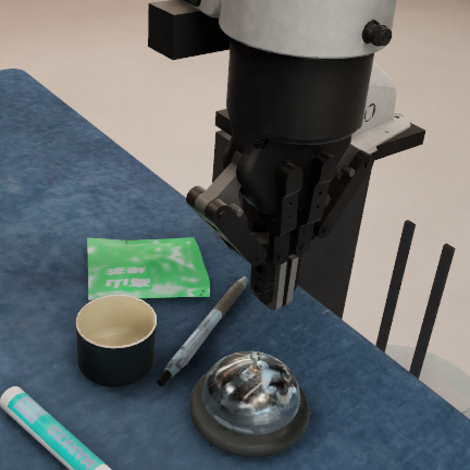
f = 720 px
Range to the silver call bell located at (242, 420)? Round it.
47 centimetres
Next, the distance between the green packet located at (106, 275) and the silver call bell located at (242, 420). Round it.
21 centimetres
Is the silver call bell located at (242, 420) small enough across to fit a 3.3 centimetres opening? Yes or no?
no
How far does the grey pen located at (224, 306) lie from the point of view of this shot? Round it.
59 centimetres
how wide would u say the black cup located at (116, 323) is
Round it.
6 centimetres
Guess how far the black cup located at (116, 323) is from the lens. Round it.
55 centimetres
